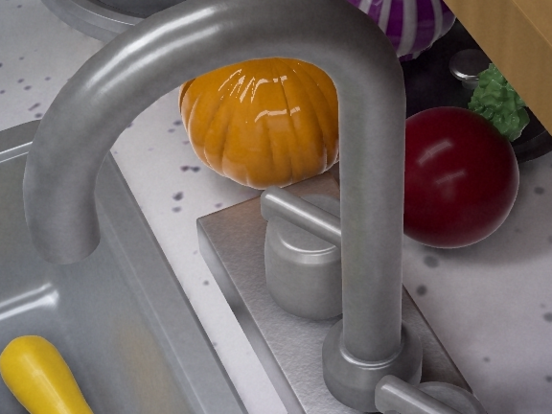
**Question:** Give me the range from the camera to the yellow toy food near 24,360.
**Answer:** 56.8 centimetres

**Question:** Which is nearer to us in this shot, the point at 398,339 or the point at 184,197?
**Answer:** The point at 398,339

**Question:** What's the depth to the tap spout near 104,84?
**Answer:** 35.6 centimetres

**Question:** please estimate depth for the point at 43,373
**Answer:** 56.5 centimetres

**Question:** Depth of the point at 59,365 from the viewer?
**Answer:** 57.1 centimetres

